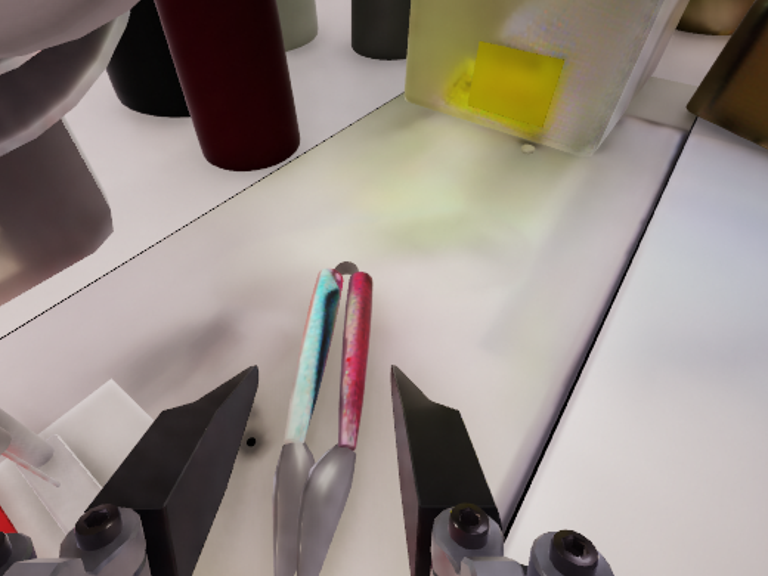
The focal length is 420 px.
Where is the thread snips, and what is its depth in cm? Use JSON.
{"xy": [316, 498], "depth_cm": 10.3}
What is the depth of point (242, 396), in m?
0.108
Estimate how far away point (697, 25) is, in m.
0.351
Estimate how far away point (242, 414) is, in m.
0.108
